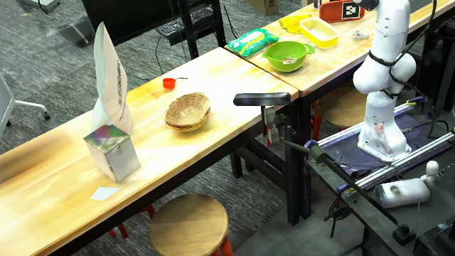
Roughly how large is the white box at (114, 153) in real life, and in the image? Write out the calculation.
Physical span ≈ 20.9 cm
Endpoints: (101, 126), (125, 177)
Span in pixels = sqrt((125 - 101)^2 + (177 - 126)^2) = 56 px
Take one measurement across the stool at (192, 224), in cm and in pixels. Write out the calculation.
Physical span ≈ 34.0 cm
Endpoints: (150, 224), (228, 224)
Span in pixels = 228 - 150 = 78 px
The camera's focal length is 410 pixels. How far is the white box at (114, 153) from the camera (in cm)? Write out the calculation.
Distance from the camera = focal length * physical span / span in pixels = 410 * 20.9 / 56 = 153.0 cm
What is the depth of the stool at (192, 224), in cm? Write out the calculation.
Distance from the camera = focal length * physical span / span in pixels = 410 * 34.0 / 78 = 178.7 cm
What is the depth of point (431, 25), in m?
2.249
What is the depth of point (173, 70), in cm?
207.7
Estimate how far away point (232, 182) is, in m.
2.756
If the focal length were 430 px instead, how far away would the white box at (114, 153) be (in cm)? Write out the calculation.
Distance from the camera = focal length * physical span / span in pixels = 430 * 20.9 / 56 = 160.5 cm
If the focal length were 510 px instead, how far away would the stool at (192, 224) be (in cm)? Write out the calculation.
Distance from the camera = focal length * physical span / span in pixels = 510 * 34.0 / 78 = 222.3 cm
